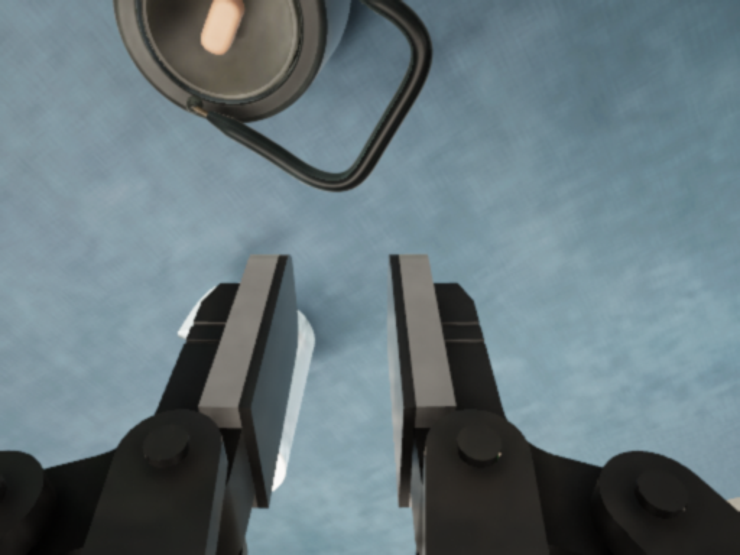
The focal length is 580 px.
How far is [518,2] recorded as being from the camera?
0.27m

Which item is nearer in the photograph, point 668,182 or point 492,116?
point 492,116

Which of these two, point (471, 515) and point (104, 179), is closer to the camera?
point (471, 515)

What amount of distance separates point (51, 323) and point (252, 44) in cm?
27.1

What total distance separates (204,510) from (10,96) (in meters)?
0.32

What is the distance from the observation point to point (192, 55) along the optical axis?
0.23 metres

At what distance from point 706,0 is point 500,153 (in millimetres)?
115

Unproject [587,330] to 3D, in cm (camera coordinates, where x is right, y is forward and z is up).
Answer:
(14.8, 39.5, -3.6)

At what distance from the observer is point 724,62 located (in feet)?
0.94

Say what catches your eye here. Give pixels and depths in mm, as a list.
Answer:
- black teapot (234, 114): 236 mm

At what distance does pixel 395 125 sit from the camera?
8.30 inches

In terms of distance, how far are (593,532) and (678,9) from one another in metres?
0.29

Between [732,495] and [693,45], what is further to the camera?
[732,495]

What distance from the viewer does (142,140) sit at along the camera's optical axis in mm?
316

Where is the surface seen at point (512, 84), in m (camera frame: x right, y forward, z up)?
(0.072, 0.295, 0.098)

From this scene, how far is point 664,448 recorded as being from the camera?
1.548ft

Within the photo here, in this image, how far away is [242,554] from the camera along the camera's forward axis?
0.08 meters

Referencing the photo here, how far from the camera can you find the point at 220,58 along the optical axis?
0.23 m
